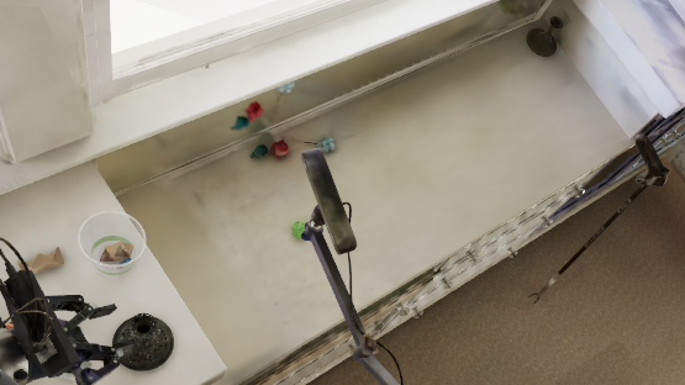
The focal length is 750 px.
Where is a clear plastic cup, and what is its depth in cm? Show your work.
Position in the image: (107, 226)
Edge pixels: (89, 217), (134, 262)
Size in the image = √((134 − 89)² + (262 − 217)²) = 64 px
Physical size ≈ 10.0 cm
Distance from the camera = focal length × physical size / size in the image = 750 × 10.0 / 64 = 117.2 cm
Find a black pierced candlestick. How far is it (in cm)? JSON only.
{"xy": [143, 326], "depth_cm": 118.2}
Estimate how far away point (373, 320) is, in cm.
182.4
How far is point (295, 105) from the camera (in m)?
1.66
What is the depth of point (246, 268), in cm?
156.3
